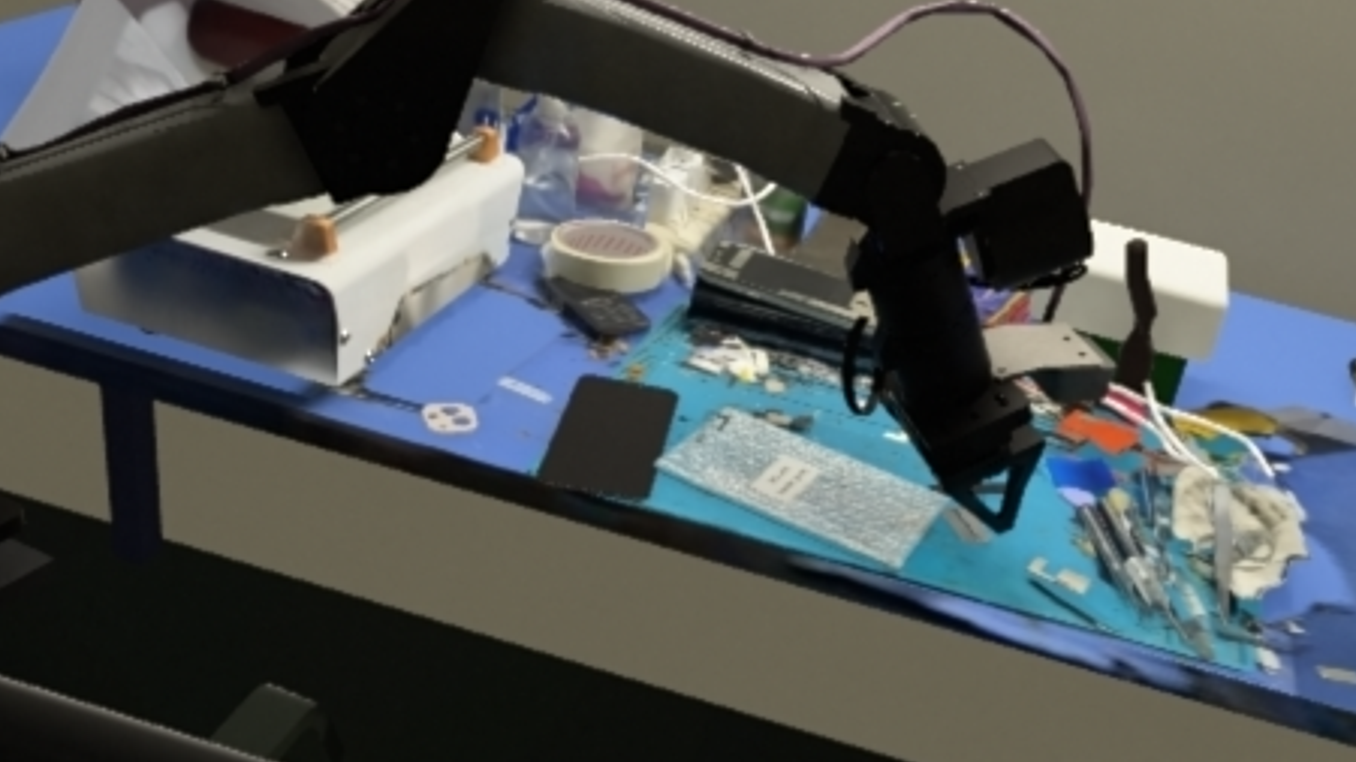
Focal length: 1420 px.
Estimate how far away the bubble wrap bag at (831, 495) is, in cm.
96.0
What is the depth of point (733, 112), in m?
0.699
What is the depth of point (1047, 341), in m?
0.861
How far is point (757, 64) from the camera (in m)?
0.702
